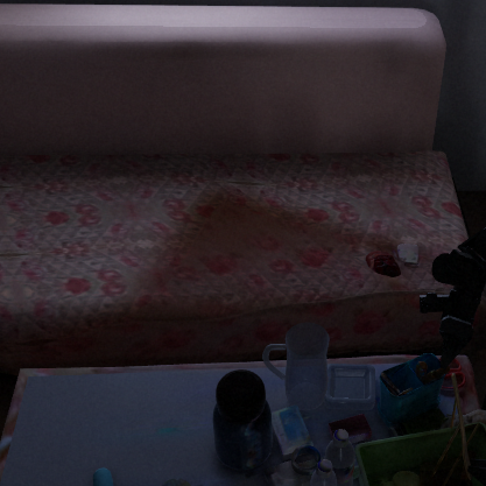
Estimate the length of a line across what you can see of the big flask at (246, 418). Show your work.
Physical span ≈ 12.6 cm
Edges: (213, 421), (271, 417)
Span in the image = sqrt((271 - 213)^2 + (421 - 417)^2) = 58 px
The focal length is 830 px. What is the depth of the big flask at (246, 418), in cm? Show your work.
Depth = focal length * physical span / span in the image = 830 * 12.6 / 58 = 180.3 cm
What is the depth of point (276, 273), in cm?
242.6
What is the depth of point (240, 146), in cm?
283.5
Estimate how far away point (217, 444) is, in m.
1.867
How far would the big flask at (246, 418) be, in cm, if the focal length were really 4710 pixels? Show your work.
Depth = focal length * physical span / span in the image = 4710 * 12.6 / 58 = 1023.2 cm
